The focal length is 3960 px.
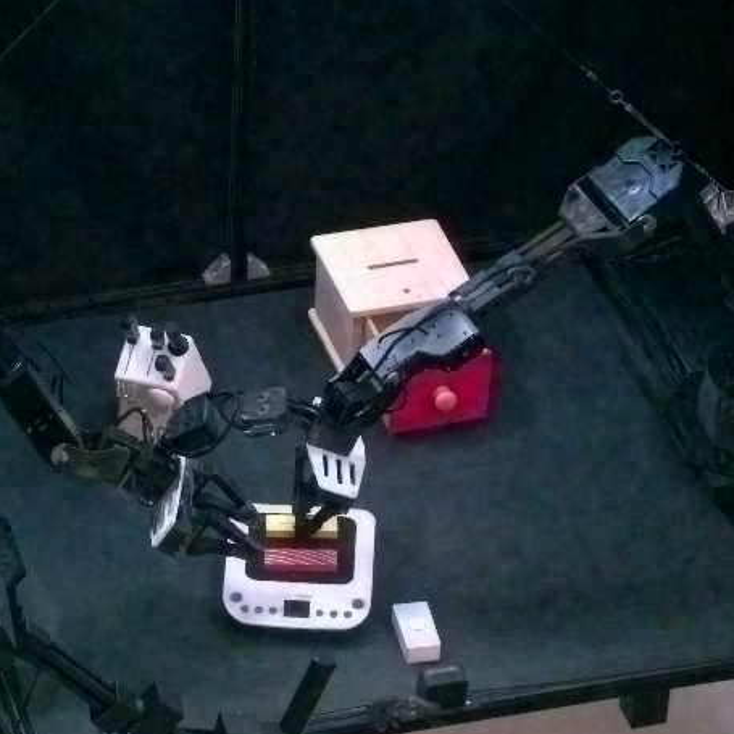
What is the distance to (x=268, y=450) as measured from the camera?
14.228ft

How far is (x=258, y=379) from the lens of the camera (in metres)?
4.440

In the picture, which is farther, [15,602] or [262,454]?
[262,454]

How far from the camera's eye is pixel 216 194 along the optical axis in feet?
14.768

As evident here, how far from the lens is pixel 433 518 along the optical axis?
4.254m

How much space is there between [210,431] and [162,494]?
0.333ft

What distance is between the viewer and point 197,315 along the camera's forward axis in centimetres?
453.3

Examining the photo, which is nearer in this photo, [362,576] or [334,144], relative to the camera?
[362,576]

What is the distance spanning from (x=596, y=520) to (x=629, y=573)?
94 mm

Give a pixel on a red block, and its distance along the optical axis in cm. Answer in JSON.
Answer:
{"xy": [326, 558], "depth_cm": 412.1}

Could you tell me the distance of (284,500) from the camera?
14.001 feet

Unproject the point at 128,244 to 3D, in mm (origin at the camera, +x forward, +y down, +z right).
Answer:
(4504, -139, -271)

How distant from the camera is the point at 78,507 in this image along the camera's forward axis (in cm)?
424.2

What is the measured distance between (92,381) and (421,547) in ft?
1.497

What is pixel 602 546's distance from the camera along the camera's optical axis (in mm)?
4230

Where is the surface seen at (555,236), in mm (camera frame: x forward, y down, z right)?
(4053, -133, 193)

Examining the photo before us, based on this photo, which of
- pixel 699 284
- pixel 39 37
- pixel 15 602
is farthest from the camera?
pixel 699 284

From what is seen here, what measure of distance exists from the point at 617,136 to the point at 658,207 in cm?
61.2
